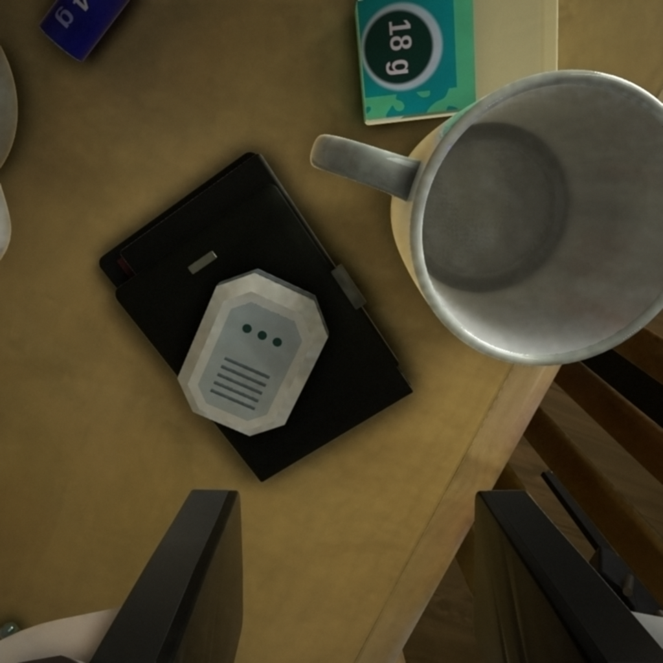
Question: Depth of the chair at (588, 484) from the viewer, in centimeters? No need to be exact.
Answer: It's about 33 centimeters away.

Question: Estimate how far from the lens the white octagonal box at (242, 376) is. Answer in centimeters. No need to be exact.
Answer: It's roughly 20 centimeters from the lens.

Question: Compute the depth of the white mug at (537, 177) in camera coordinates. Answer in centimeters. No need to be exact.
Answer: The white mug at (537, 177) sits about 21 centimeters away.

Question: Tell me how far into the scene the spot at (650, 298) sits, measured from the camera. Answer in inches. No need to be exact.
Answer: The depth is 6 inches.

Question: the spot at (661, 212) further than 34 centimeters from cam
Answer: No

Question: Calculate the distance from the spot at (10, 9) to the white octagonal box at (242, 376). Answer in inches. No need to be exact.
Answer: Just about 6 inches.

